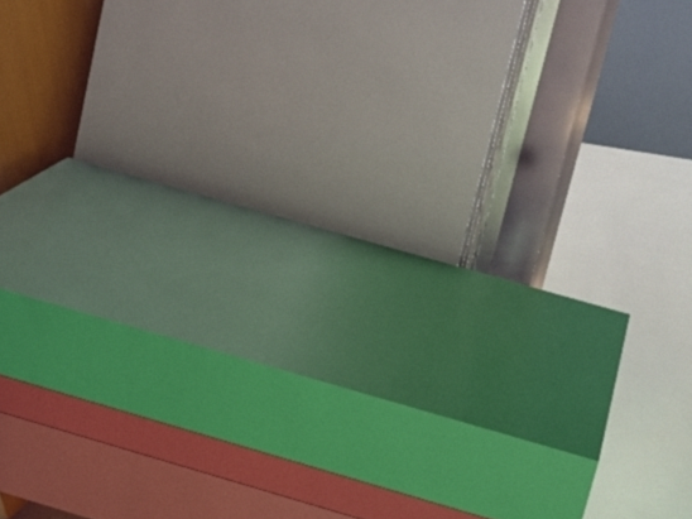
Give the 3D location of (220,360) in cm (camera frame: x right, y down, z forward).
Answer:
(-3.9, 3.1, 60.5)

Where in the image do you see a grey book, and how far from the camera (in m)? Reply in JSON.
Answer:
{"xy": [524, 99], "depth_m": 0.839}

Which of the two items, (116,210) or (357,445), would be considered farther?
(116,210)

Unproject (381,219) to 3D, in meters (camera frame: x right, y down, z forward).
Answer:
(0.014, -0.016, 0.759)

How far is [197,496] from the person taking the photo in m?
0.618

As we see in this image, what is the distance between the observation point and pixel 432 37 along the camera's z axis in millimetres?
738

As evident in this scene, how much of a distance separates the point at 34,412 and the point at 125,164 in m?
0.176

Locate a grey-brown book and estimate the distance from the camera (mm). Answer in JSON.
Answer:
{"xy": [563, 90], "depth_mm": 836}

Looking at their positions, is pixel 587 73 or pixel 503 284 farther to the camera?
pixel 587 73

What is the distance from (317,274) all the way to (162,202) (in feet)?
0.259

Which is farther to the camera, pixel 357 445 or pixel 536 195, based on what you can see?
pixel 536 195

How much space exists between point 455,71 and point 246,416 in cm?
19.3

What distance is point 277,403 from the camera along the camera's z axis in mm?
605

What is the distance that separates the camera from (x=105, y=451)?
0.621 m

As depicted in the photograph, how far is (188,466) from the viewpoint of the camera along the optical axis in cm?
61.6

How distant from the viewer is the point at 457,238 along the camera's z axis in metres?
0.755

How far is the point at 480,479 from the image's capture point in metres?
0.598

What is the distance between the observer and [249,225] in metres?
0.746

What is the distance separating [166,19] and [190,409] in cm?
20.4

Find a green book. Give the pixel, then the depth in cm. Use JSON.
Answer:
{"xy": [318, 388], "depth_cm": 60.1}
